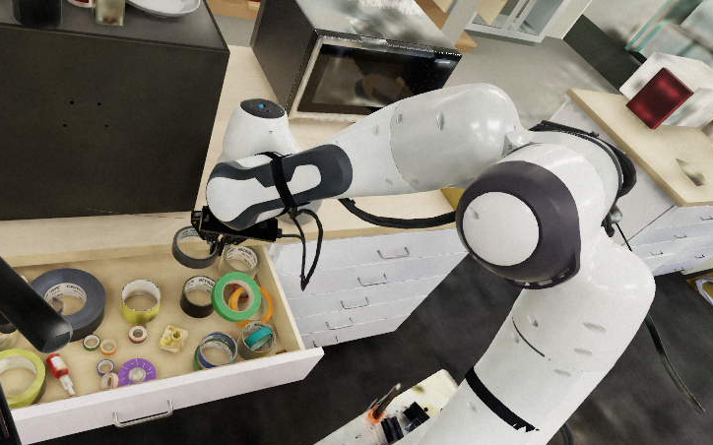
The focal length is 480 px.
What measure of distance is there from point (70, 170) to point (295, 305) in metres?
0.816

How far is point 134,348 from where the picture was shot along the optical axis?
974mm

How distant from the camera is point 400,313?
194.4 centimetres

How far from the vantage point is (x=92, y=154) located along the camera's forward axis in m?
0.839

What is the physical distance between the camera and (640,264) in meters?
0.472

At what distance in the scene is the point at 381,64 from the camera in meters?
1.427

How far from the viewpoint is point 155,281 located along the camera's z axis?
1.097m

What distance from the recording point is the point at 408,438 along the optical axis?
2.407 feet

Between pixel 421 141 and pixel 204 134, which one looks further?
pixel 204 134

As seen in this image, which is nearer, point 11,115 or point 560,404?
point 560,404

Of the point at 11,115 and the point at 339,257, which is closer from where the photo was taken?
the point at 11,115

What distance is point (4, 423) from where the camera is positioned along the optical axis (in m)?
0.406

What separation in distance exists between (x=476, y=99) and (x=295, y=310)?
115.4cm

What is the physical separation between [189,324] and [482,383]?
731 mm

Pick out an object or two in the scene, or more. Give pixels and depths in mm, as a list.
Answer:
- dark grey tape (179, 236): 926 mm
- black tub (30, 0): 617 mm
- microwave (340, 29): 1330 mm
- drawer (328, 285): 1472 mm

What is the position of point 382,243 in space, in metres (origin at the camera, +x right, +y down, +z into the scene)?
(0.073, 0.062, 1.400)

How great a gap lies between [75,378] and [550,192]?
3.015 feet

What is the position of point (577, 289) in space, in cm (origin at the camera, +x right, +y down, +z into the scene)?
(20.3, 6.3, 46.3)
